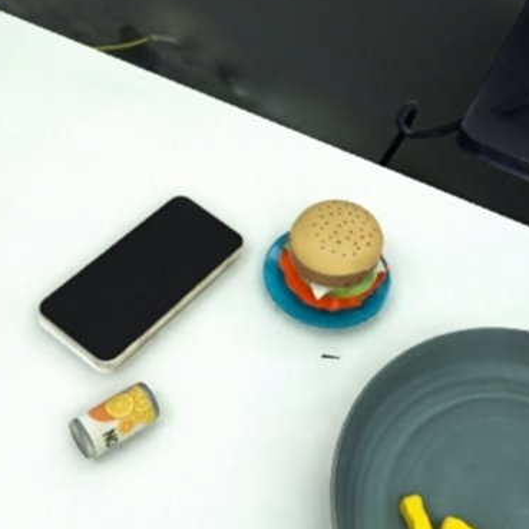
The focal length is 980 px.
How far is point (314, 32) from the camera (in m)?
2.118
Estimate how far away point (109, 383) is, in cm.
66.5
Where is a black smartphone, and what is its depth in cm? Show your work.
Pixel: (187, 254)
Edges: (67, 345), (212, 215)
Apparent size = sqrt((212 - 67)^2 + (345 - 215)^2) = 195 px
Real size: about 14.9 cm
Depth = focal length * real size / apparent size = 980 * 14.9 / 195 = 74.9 cm
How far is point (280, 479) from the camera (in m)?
0.641
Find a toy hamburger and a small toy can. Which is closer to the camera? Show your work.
Toy hamburger: at (350, 250), depth: about 69.9 cm
Small toy can: at (93, 430), depth: about 61.2 cm
Comparison: 61.2 < 69.9
Closer: small toy can
